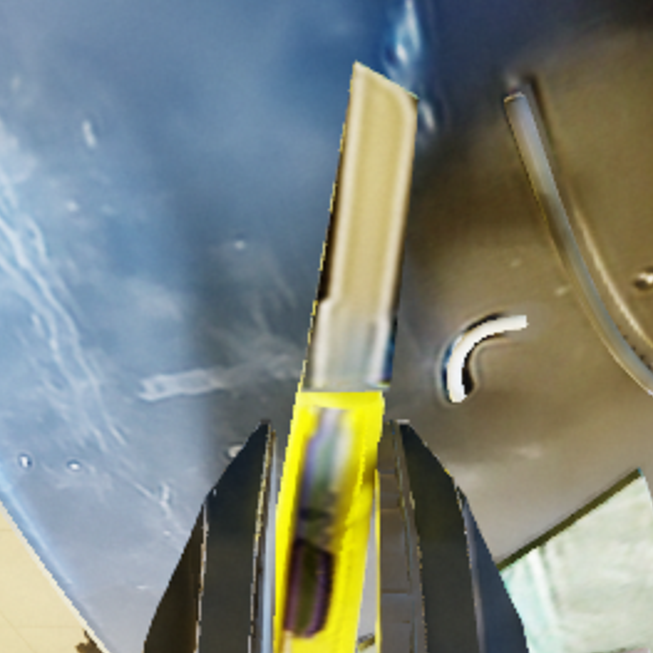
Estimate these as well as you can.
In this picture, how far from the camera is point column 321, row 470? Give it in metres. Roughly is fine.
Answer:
0.12 metres.
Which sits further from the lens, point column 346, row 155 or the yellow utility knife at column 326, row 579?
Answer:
The yellow utility knife at column 326, row 579.
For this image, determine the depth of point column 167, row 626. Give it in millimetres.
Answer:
95 millimetres.
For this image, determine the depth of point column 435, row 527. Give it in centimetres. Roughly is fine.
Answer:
10 centimetres.
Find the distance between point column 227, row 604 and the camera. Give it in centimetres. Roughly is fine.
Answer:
9 centimetres.
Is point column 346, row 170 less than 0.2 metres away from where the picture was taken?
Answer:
Yes.
